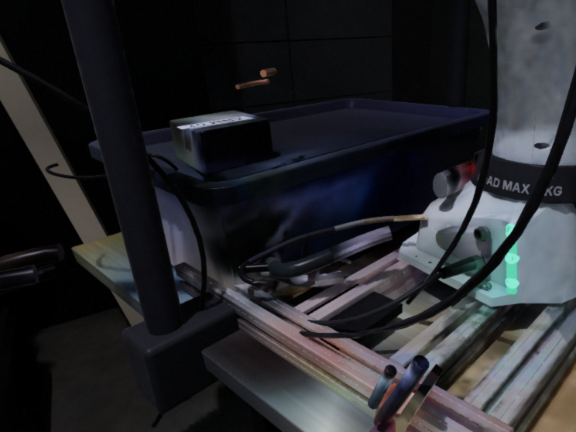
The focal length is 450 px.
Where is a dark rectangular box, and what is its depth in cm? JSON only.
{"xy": [207, 155], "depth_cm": 52.5}
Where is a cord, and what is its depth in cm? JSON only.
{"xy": [353, 224], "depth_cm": 54.7}
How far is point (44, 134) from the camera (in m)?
1.142
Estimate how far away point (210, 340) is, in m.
0.475
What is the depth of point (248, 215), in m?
0.492
